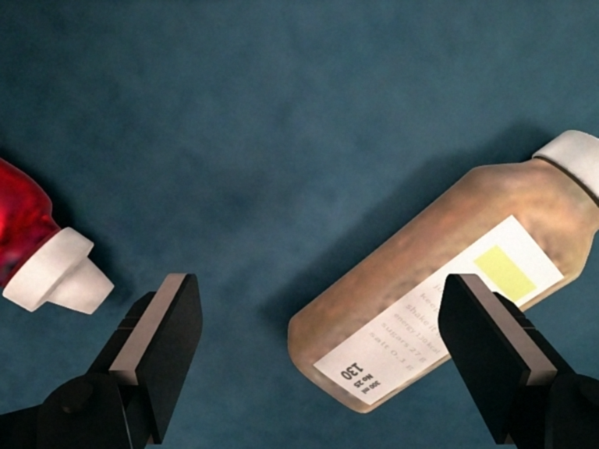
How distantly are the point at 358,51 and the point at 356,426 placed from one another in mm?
239

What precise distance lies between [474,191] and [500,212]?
0.014 metres

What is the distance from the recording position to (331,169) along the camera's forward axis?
0.173 meters

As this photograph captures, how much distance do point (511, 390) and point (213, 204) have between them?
0.476 feet

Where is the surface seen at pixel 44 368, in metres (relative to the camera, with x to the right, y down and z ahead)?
(-0.163, 0.092, 0.227)

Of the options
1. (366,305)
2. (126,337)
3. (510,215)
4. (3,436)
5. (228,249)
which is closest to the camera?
(3,436)

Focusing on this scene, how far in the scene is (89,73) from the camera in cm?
15.4

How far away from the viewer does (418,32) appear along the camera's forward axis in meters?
0.148

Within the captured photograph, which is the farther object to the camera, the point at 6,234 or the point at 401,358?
the point at 401,358

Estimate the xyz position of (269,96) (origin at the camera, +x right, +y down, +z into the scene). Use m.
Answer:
(-0.013, -0.057, 0.159)

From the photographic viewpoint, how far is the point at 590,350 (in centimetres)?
22.2

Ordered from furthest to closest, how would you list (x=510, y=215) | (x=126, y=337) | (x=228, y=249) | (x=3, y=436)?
(x=228, y=249) → (x=510, y=215) → (x=126, y=337) → (x=3, y=436)

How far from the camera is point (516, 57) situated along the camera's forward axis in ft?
0.499

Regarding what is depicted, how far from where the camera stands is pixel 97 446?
5.4 cm

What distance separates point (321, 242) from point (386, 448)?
17.9 cm

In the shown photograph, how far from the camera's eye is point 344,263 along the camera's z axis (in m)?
0.195

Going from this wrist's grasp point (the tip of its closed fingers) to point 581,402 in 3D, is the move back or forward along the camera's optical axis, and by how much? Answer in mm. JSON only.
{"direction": "back", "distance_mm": 47}

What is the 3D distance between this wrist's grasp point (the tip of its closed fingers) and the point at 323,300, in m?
0.078

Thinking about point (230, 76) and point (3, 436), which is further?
point (230, 76)

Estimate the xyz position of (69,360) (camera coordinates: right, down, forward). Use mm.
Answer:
(-145, 86, 224)

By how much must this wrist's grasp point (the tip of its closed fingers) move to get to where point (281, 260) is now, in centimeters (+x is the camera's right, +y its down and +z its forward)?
(-1.6, -0.2, 8.6)

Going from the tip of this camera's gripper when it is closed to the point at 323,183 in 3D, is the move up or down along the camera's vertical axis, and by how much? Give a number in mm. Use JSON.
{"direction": "up", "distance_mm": 42}

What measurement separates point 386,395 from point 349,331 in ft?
0.154

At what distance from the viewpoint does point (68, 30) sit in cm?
14.7

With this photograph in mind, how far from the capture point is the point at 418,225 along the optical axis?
0.165 metres

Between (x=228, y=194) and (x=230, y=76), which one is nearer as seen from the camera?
(x=230, y=76)

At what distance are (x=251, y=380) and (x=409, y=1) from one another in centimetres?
22.4
